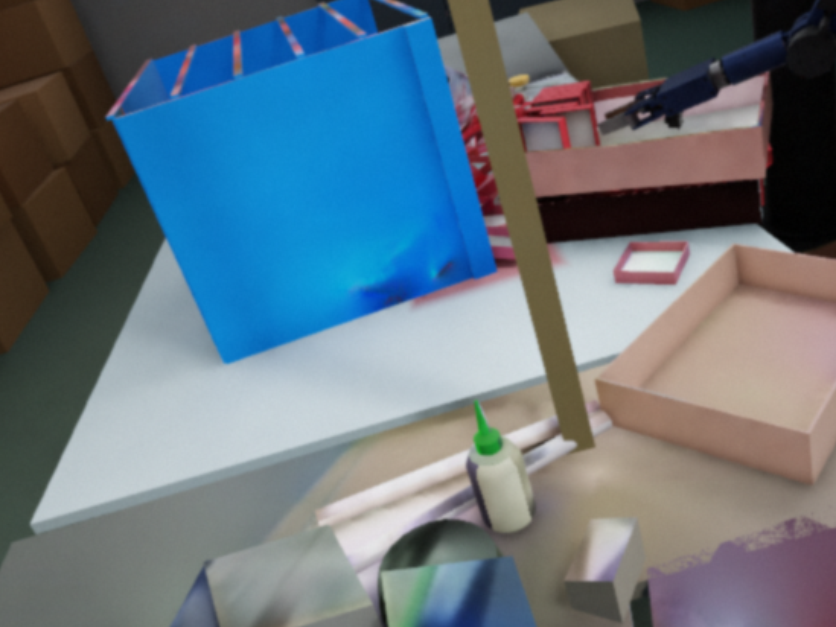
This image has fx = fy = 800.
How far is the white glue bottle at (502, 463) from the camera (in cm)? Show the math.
Actual size ≈ 5.6 cm
Edge pixels: (468, 474), (522, 457)
Apparent size = √((522 − 468)² + (474 − 457)²) = 57 px
Distance from the camera = focal length × actual size ÷ apparent size = 800 × 5.6 ÷ 57 = 78.6 cm
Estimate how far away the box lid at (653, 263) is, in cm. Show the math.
Actual size ≈ 9.8 cm
Edge pixels: (616, 263), (685, 263)
Apparent size = 685 − 616 = 69 px
Distance from the camera = focal length × actual size ÷ apparent size = 800 × 9.8 ÷ 69 = 113.6 cm
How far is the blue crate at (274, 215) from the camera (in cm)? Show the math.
Actual size ≈ 46.8 cm
Edge pixels: (158, 221), (458, 119)
Apparent size = √((458 − 158)² + (221 − 119)²) = 317 px
Distance from the camera = focal length × actual size ÷ apparent size = 800 × 46.8 ÷ 317 = 118.1 cm
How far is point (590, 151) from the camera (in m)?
1.23
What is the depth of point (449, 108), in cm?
119.7
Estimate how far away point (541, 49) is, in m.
2.57
